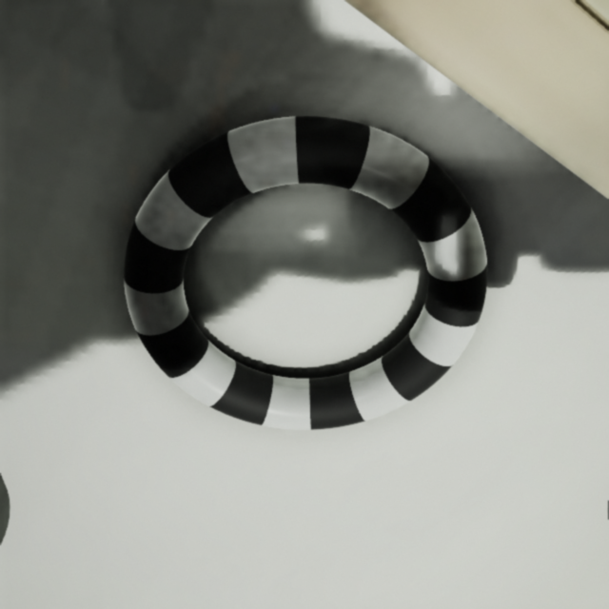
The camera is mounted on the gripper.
What is the direct line distance between the striped ring at (x=156, y=304) and point (x=189, y=174)? Reply in plain English.

Roughly 0.9 inches.

Estimate depth: the striped ring at (x=156, y=304). Reply in plain English.

Estimated at 4.4 inches.

Tell me the distance from the viewpoint to point (x=19, y=13). Reply in plain English.

That's 3.7 inches.

Looking at this photo, is point (x=98, y=23) or point (x=433, y=410) farther from where the picture was taken? Reply in plain English.

Point (x=433, y=410) is further.

Which is the closer of the two, point (x=194, y=599) or point (x=147, y=225)? Reply in plain English.

Point (x=147, y=225) is nearer.

Please tell me the depth of point (x=333, y=605) as seen from the camera. Reply in plain English.

I'd say 7.0 inches.

